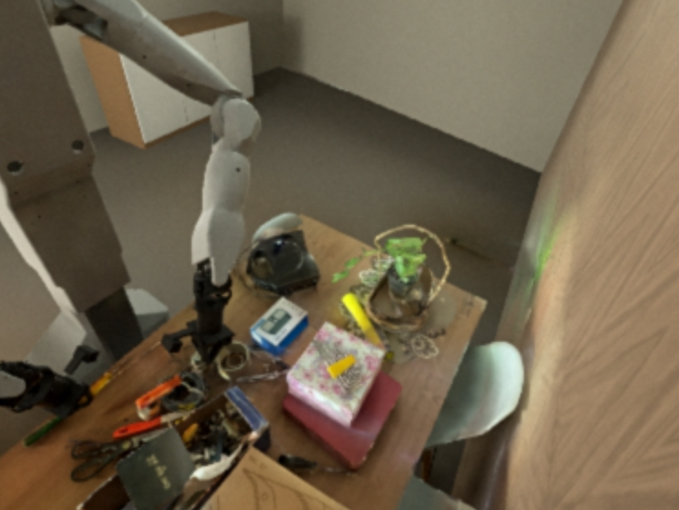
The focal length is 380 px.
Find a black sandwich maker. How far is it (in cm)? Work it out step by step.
Position in the image: (292, 265)
Edge pixels: (247, 274), (313, 258)
Size in pixels = √((313 − 247)² + (274 − 258)²) = 68 px
Physical size ≈ 22.0 cm
Distance = focal length × physical size / size in pixels = 380 × 22.0 / 68 = 122.9 cm
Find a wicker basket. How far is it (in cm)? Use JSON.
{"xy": [415, 311], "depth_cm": 124.9}
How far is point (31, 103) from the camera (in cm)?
73.8
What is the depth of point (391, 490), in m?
0.865
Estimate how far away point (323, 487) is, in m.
0.859
